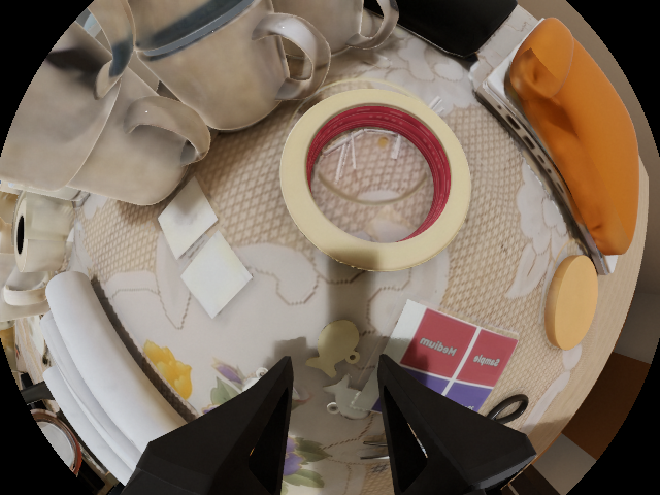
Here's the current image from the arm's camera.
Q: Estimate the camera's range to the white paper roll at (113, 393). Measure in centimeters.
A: Estimated at 9.6 centimeters.
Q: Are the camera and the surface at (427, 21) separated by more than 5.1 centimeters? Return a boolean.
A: True
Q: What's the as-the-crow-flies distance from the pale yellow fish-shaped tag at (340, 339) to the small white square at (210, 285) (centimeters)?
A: They're about 9.1 centimeters apart.
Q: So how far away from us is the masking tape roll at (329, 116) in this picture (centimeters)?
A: Around 11.8 centimeters.
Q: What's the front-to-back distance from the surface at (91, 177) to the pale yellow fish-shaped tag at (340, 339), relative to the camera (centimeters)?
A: Approximately 6.4 centimeters.
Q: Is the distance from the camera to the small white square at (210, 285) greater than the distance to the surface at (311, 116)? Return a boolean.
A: True
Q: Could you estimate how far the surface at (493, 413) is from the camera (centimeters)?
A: 12.9 centimeters, roughly.
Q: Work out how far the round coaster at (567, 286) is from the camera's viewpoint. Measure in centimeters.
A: The depth is 12.3 centimeters.
